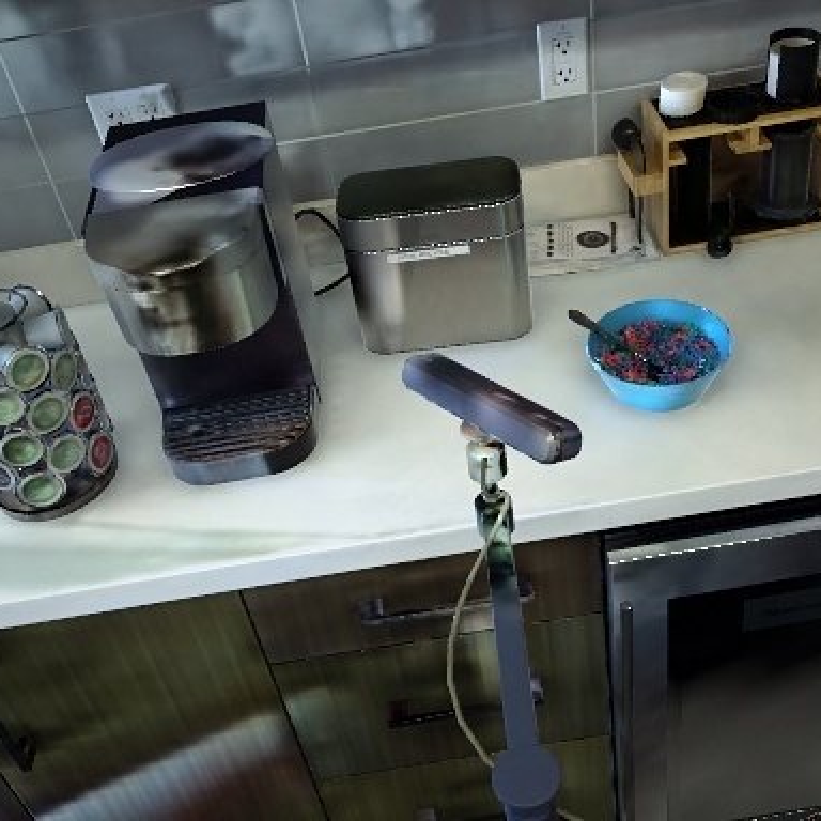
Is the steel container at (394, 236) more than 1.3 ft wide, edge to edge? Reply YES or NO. NO.
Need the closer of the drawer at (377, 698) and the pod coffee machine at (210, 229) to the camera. The pod coffee machine.
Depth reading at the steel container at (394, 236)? About 4.5 ft.
